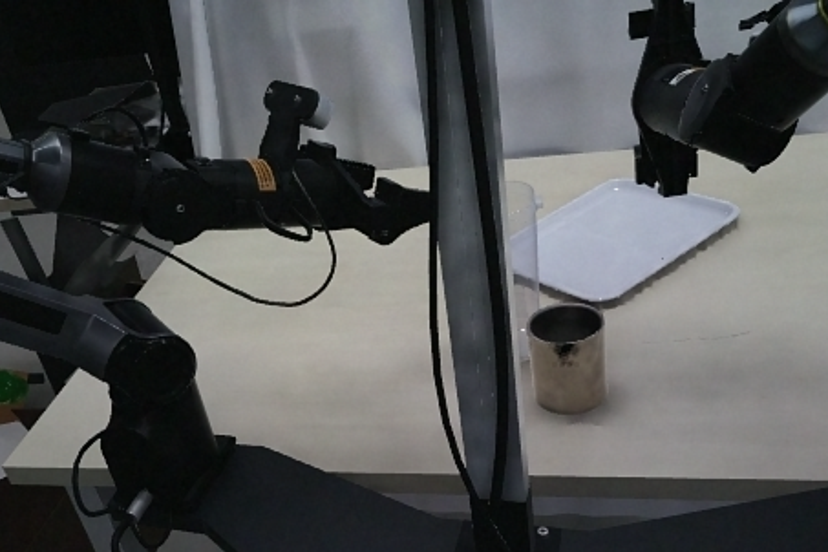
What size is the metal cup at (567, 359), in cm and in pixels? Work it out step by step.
True span ≈ 10.5 cm
Edges: (564, 303), (570, 414)
Apparent span = √((570 − 564)² + (414 − 303)²) = 111 px
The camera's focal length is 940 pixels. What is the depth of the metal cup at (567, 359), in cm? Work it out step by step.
Depth = focal length × true span ÷ apparent span = 940 × 10.5 ÷ 111 = 88.9 cm
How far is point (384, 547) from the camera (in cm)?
73.1
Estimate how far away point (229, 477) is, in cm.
83.4
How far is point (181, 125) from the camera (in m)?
1.61
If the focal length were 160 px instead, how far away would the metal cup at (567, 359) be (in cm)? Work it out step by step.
Depth = focal length × true span ÷ apparent span = 160 × 10.5 ÷ 111 = 15.1 cm
